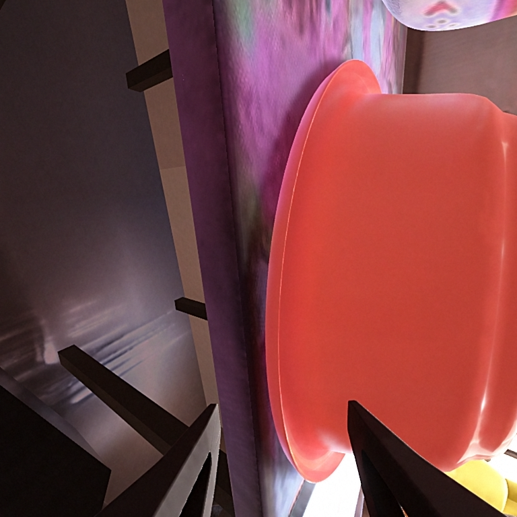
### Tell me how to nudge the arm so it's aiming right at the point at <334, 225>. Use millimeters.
29 right / 67 up

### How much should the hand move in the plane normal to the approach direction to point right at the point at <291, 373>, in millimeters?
8 right / 17 down

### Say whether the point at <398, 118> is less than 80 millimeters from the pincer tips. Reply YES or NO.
NO

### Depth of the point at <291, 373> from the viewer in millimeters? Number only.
144

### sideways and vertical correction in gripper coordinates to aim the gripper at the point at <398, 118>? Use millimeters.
70 right / 125 up

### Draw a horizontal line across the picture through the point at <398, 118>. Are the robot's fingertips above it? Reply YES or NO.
NO

